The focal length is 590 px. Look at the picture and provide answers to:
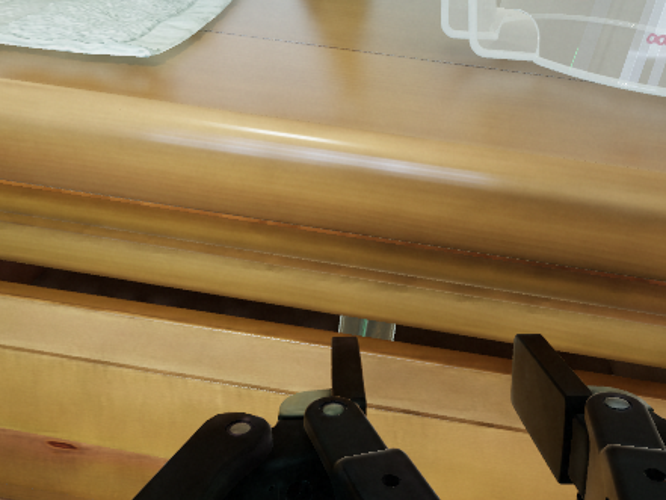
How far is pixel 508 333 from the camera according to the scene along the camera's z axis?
259mm

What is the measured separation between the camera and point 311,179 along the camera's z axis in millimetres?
175

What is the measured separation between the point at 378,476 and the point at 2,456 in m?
0.297

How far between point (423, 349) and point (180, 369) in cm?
10.9

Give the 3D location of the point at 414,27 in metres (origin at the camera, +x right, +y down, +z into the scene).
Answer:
(0.039, -0.105, 0.281)

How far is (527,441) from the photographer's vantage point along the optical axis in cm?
25.9

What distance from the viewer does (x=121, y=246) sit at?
0.262 meters

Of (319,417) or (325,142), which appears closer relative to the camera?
(319,417)

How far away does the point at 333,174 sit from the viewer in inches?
6.83

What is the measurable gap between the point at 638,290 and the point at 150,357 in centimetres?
19.9

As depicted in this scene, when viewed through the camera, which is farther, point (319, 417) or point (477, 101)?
point (477, 101)

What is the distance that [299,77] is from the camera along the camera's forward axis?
205 millimetres

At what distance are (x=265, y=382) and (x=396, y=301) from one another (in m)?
0.069

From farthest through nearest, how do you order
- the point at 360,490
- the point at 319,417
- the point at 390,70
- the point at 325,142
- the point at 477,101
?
the point at 390,70, the point at 477,101, the point at 325,142, the point at 319,417, the point at 360,490

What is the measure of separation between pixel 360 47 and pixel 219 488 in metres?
0.193

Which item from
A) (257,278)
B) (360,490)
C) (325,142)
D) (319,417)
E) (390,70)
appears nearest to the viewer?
(360,490)

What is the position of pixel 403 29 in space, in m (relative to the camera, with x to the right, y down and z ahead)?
(0.033, -0.103, 0.276)

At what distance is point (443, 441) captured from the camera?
0.872ft

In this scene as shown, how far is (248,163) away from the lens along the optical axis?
175 mm

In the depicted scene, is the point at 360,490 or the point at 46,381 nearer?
the point at 360,490

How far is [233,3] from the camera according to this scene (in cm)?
28.7

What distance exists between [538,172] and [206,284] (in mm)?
157

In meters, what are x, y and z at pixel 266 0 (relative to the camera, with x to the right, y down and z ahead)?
(-0.034, -0.126, 0.299)
